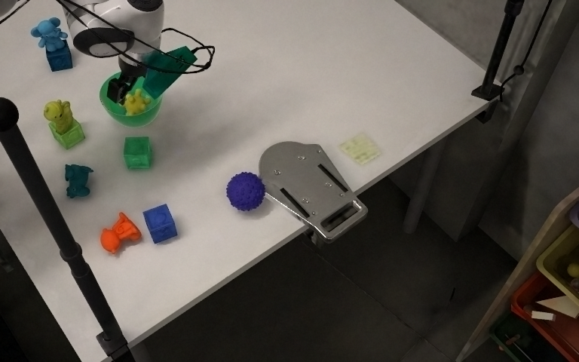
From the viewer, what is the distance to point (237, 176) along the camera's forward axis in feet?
4.645

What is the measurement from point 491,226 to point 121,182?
52.53 inches

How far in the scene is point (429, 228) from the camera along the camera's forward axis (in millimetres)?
2299

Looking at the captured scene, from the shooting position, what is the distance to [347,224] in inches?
55.59

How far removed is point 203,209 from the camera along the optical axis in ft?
4.763

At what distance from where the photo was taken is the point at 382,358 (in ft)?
6.634

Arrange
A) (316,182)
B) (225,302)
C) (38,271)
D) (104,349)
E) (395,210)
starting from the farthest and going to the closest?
(395,210) > (225,302) > (316,182) > (38,271) > (104,349)

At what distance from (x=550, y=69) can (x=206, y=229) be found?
96.3 cm

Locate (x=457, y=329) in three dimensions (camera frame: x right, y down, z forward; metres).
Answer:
(0.542, 0.479, 2.081)

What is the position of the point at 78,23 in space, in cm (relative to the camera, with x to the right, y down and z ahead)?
(-38.3, -28.5, 117.2)

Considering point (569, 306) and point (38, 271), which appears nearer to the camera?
point (38, 271)

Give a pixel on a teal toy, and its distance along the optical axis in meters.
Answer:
(75, 188), 1.446 meters

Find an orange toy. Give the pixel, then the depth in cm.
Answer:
[133, 232], 136.6 cm

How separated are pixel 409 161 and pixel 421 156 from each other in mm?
83

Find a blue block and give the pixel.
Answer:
[155, 218]

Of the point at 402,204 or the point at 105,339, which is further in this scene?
the point at 402,204

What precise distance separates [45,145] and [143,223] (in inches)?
13.37

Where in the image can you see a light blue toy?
(47,26)

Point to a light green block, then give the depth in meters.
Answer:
[69,140], 1.529 meters

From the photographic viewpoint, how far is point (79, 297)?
4.340 feet

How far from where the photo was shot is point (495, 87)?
1.667 metres

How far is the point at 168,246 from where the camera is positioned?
139.4 cm

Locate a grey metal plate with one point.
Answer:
(306, 195)
